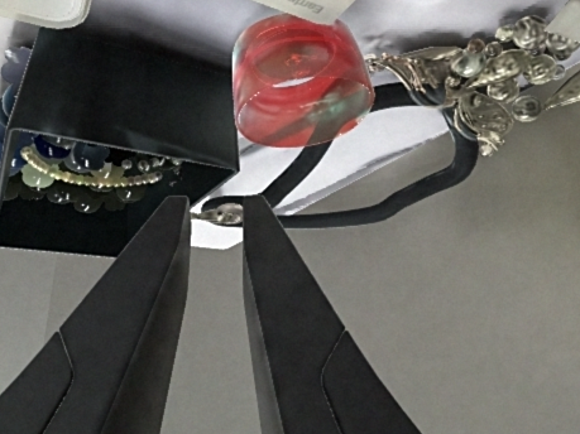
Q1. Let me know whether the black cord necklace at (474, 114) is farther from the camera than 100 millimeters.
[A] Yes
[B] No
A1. A

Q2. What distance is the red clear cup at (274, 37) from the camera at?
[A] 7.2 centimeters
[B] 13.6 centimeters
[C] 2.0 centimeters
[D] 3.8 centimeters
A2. B

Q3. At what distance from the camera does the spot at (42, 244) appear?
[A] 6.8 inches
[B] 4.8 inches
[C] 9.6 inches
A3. C

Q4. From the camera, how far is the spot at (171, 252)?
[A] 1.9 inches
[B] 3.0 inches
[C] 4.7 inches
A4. B

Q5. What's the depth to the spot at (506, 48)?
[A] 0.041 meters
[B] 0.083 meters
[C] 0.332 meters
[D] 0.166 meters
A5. D

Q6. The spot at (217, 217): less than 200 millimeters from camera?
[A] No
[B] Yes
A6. B

